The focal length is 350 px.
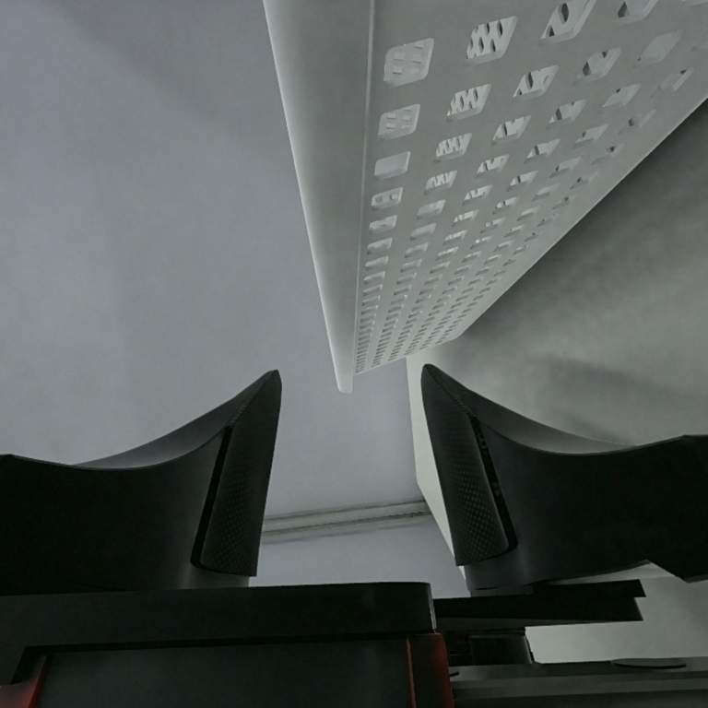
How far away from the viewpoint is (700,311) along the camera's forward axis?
10.6 cm

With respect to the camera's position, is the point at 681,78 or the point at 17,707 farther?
the point at 681,78

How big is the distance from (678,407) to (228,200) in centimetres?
57.5

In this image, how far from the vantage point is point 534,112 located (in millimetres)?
73

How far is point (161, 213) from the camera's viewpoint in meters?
0.535

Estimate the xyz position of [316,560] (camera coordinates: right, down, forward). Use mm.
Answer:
(-56, 310, 529)

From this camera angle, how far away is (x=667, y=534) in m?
0.037

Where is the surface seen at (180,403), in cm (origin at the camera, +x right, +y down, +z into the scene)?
(-28.0, 8.0, 56.9)

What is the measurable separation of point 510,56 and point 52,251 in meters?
0.684

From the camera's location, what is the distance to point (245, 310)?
0.558 metres

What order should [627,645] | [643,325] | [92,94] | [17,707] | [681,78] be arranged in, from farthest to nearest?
[92,94], [627,645], [643,325], [681,78], [17,707]

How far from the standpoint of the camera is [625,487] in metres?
0.042

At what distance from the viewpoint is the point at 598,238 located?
5.59 inches

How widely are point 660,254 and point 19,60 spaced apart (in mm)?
793

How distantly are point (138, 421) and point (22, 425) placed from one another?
0.179m

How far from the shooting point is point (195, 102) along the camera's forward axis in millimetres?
520

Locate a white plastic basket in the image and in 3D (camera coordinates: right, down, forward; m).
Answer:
(355, 34), at (0.000, -0.032, 0.035)

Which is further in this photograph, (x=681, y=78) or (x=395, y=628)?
(x=681, y=78)
